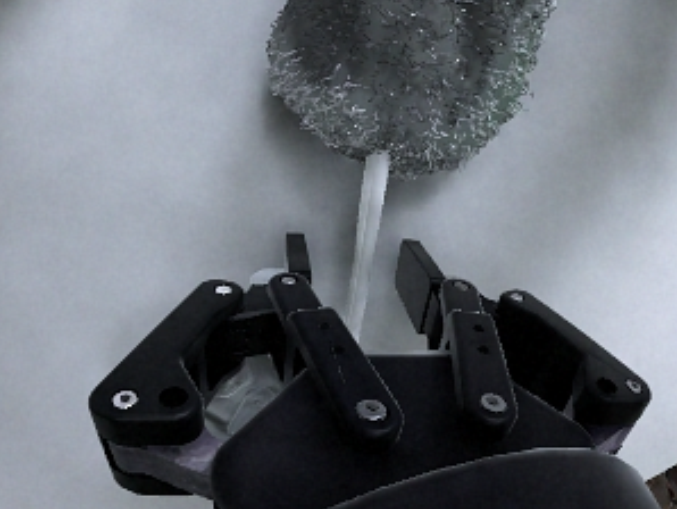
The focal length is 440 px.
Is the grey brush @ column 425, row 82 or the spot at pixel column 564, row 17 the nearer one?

the grey brush @ column 425, row 82

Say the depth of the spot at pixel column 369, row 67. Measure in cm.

10.8 centimetres

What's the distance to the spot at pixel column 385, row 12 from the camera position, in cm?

10.1 centimetres

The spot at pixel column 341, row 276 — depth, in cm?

18.5 centimetres

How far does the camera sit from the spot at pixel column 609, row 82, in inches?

6.3 inches

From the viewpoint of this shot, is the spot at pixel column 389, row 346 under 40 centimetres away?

yes

